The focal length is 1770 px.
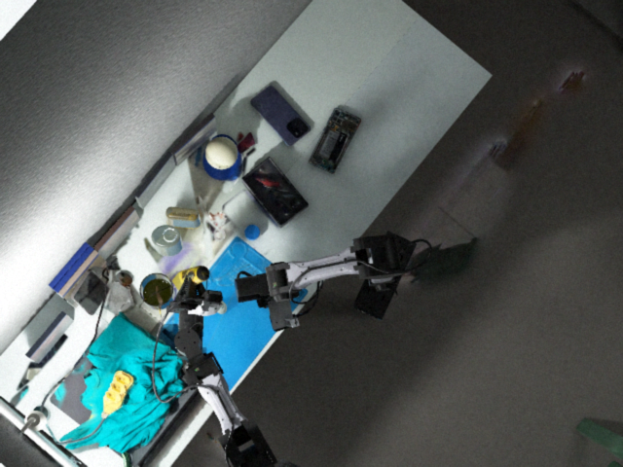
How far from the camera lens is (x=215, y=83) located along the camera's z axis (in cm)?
418.0

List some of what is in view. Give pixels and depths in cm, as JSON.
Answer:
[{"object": "black box", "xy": [277, 209], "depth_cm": 438.4}, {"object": "yellow tube", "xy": [196, 274], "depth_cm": 407.1}, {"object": "game case", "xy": [113, 241], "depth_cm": 428.5}, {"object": "purple phone", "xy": [288, 123], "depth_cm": 442.1}]

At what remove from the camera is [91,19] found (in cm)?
288.2

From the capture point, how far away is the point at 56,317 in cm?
417.4

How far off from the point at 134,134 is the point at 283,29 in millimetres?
758

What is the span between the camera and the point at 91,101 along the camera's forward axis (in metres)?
3.279

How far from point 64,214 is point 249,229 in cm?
68.9

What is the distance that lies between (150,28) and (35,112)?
0.358 m

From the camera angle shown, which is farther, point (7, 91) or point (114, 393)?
point (114, 393)

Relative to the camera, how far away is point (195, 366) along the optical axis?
4067 millimetres

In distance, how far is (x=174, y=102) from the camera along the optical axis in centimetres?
393.5

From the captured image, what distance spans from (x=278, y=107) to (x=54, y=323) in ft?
2.585

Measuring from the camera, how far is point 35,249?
379.4cm

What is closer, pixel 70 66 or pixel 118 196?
pixel 70 66

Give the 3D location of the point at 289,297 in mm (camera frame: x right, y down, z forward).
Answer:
(-50, 145, 4010)

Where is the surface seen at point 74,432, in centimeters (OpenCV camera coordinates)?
(-56.5, 47.5, 421.2)

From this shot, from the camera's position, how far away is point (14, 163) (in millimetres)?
3120

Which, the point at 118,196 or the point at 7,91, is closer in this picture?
the point at 7,91
